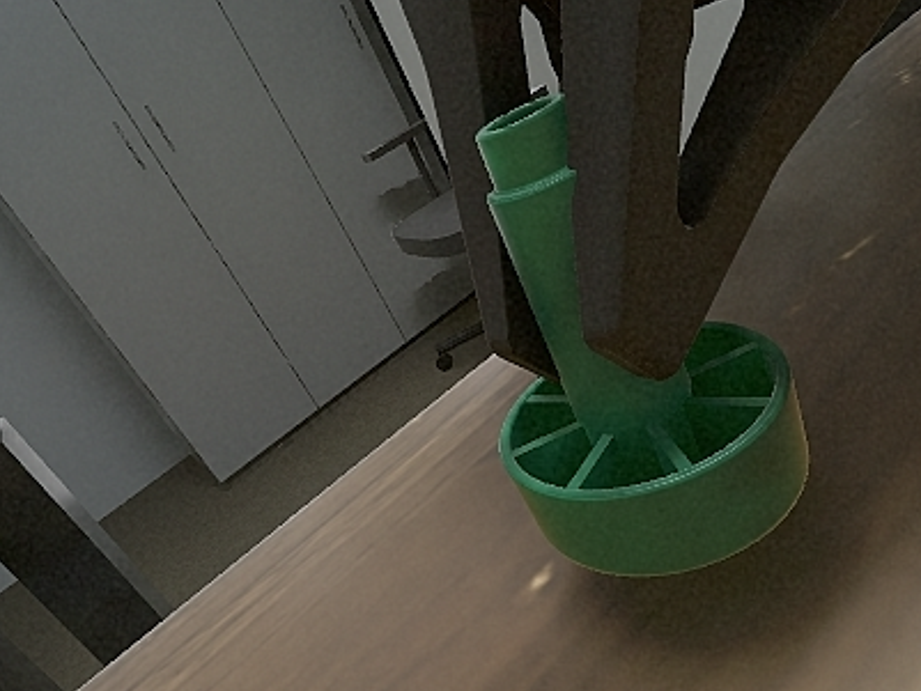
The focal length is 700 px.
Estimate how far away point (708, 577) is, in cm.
8.9
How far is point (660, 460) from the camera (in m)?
0.078
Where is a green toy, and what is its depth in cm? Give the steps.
Pixel: (607, 503)
Endpoints: (483, 128), (728, 557)
Size in pixels = √((728 - 483)² + (557 - 128)²) = 494 px
Physical size ≈ 4.9 cm
Depth = focal length × physical size / size in pixels = 700 × 4.9 / 494 = 6.9 cm
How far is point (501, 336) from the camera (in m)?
0.074
